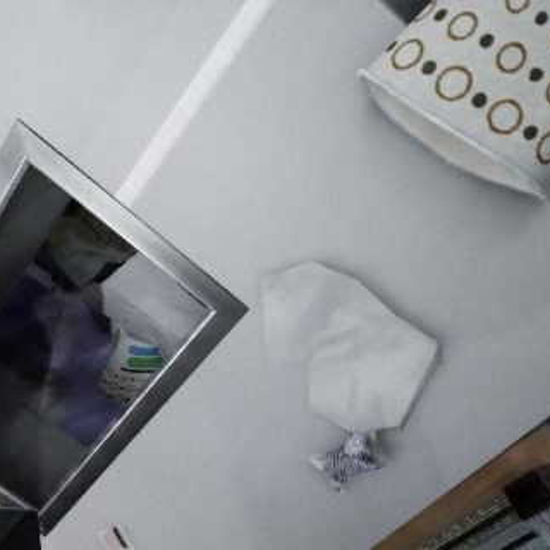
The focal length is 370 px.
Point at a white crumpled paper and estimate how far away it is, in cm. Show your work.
Pixel: (354, 349)
Edges: (261, 288), (414, 407)
Apparent size = sqrt((414 - 261)**2 + (407 - 288)**2) = 194 px
True size ~ 12.8 cm
Distance = focal length * true size / apparent size = 370 * 12.8 / 194 = 24.4 cm
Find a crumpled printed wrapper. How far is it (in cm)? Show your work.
Pixel: (356, 459)
Edges: (326, 474), (379, 446)
Apparent size = sqrt((379 - 326)**2 + (474 - 446)**2) = 60 px
True size ~ 4.4 cm
Distance = focal length * true size / apparent size = 370 * 4.4 / 60 = 27.1 cm
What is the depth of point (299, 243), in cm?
23.5
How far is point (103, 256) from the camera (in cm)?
46.8
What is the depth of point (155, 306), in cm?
43.0
